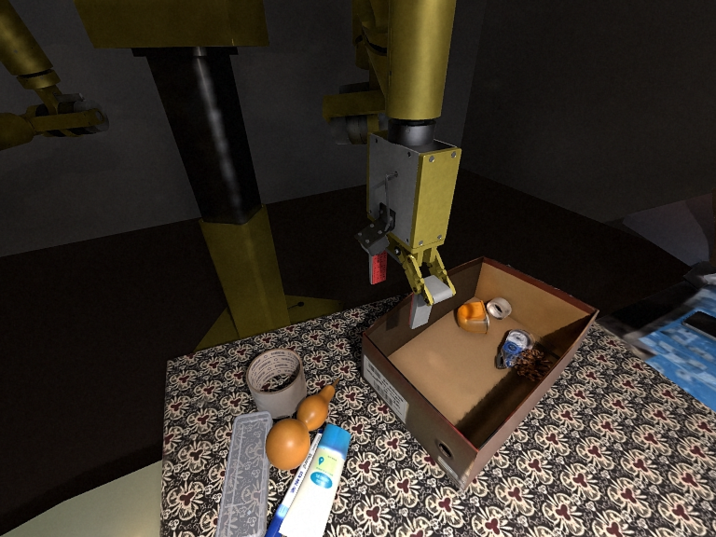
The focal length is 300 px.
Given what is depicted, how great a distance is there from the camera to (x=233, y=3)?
1.742 feet

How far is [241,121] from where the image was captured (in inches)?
29.16

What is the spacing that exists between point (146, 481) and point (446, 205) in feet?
2.025

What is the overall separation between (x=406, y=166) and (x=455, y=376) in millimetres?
370

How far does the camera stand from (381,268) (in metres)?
0.411

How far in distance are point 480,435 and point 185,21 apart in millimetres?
829

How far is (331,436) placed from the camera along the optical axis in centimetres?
39.0

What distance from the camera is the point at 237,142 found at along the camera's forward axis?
729 millimetres

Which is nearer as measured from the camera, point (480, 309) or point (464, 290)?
point (480, 309)

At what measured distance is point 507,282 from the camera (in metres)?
0.561

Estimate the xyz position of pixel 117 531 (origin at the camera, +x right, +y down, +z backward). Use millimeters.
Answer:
(-346, 379, -433)

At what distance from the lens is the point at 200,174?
2.387ft

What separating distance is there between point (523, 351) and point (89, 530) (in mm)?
697

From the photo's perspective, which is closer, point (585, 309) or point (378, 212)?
point (378, 212)

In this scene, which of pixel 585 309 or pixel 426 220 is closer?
pixel 426 220

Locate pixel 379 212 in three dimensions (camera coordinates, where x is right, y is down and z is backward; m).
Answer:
(0.023, -0.059, -0.314)

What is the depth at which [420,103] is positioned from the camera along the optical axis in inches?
9.31
